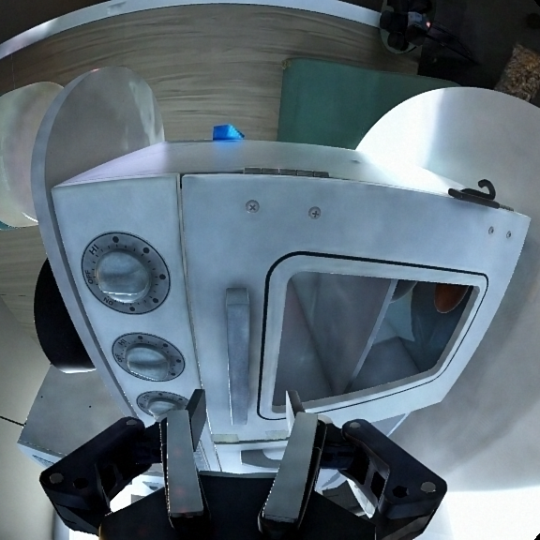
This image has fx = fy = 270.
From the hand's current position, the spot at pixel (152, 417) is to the left.
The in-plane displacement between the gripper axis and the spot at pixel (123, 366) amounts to 4.0 inches left and 0.1 inches up.
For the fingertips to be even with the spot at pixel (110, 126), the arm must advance 1.1 inches.
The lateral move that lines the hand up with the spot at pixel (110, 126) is 4.5 inches left.
